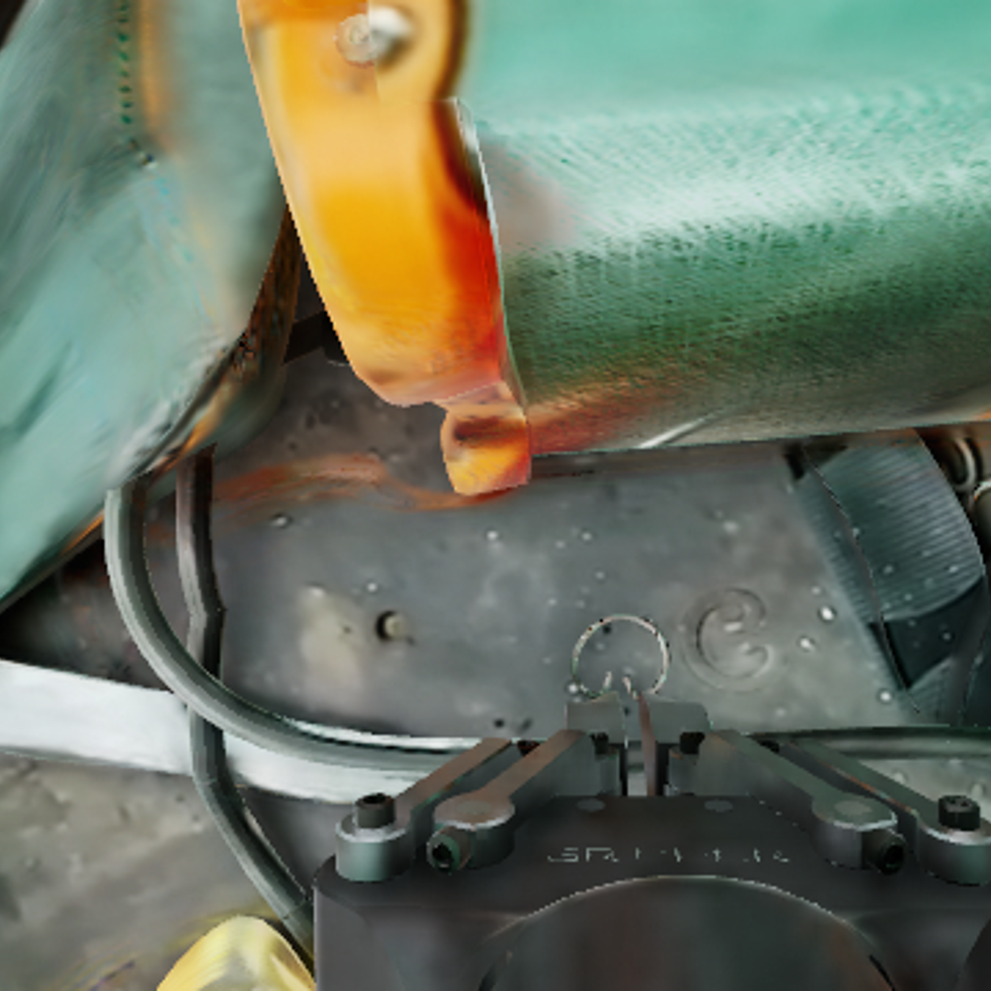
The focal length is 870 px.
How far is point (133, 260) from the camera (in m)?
0.155
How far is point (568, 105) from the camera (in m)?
0.112
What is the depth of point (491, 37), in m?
0.107
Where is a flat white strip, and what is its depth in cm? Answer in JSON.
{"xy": [86, 717], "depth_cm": 28.5}
